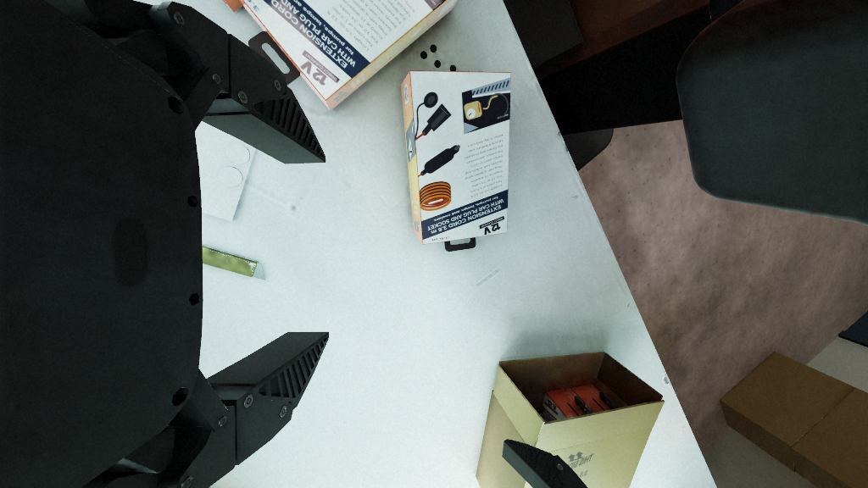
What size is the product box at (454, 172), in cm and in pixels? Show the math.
Real size ≈ 18.2 cm
Edge pixels: (453, 251), (456, 71)
Size in pixels = √((456 − 453)² + (251 − 71)²) = 180 px
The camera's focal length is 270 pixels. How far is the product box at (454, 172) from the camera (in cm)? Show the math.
Depth = focal length × real size ÷ size in pixels = 270 × 18.2 ÷ 180 = 27.3 cm
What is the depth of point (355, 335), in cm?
35.4
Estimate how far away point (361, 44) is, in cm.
22.6
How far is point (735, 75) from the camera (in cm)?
21.1
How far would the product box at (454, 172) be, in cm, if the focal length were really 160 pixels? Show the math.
Depth = focal length × real size ÷ size in pixels = 160 × 18.2 ÷ 180 = 16.2 cm
